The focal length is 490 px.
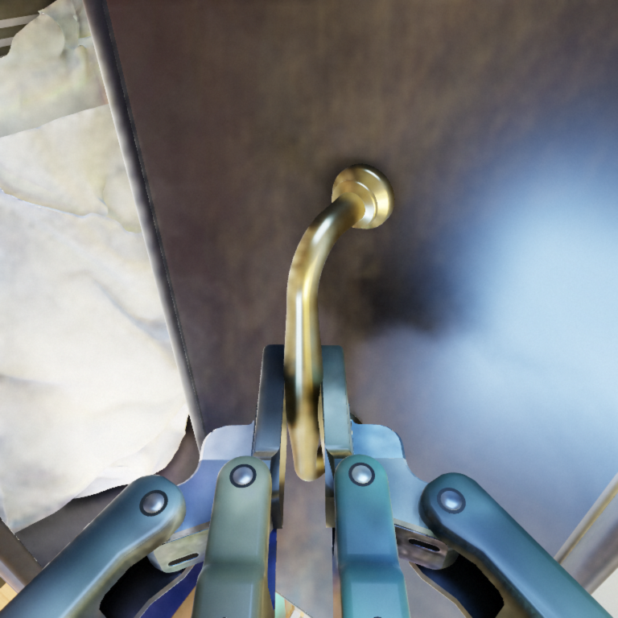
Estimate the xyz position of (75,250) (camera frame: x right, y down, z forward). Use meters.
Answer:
(-0.142, -0.035, 0.295)

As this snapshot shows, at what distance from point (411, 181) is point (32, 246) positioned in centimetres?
24.6

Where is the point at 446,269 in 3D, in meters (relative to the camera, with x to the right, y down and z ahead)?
(0.035, -0.010, 0.123)

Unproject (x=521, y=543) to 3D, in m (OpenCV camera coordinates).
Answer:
(0.042, 0.046, 0.095)

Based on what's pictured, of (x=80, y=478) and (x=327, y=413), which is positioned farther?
(x=80, y=478)

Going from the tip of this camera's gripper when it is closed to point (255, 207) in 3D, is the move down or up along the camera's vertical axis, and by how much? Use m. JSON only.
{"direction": "up", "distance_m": 0.049}

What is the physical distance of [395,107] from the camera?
107mm

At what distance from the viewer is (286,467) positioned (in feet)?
0.768

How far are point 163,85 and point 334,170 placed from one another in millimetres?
59

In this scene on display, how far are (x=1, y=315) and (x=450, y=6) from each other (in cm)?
29.2

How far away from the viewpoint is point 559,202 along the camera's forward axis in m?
0.099

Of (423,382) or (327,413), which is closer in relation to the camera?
(327,413)

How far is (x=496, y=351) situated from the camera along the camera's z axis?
12.8cm

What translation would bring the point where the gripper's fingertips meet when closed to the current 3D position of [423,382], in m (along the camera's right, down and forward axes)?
(0.037, 0.005, 0.002)

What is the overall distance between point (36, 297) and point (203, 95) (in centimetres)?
21.8

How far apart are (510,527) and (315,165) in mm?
95

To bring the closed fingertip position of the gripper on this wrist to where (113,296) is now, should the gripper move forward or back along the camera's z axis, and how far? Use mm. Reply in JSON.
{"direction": "forward", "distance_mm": 188}

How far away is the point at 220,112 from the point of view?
0.135 meters

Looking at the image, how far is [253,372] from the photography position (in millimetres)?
202

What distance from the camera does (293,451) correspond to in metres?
0.150

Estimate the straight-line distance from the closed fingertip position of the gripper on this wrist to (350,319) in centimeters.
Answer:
2.1

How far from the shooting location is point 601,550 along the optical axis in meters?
0.149

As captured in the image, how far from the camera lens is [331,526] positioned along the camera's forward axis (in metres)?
0.117

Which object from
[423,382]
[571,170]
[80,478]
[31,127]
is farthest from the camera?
[80,478]

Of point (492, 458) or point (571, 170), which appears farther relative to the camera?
point (492, 458)

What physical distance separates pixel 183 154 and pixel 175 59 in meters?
0.028

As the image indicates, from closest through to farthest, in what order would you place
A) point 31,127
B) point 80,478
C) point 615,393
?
point 615,393, point 31,127, point 80,478
